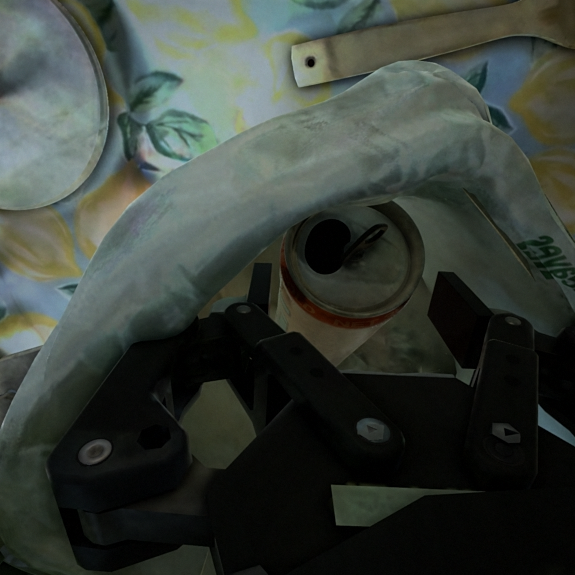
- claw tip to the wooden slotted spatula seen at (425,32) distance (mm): 209
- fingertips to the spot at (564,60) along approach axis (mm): 172
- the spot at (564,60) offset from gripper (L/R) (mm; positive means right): 173
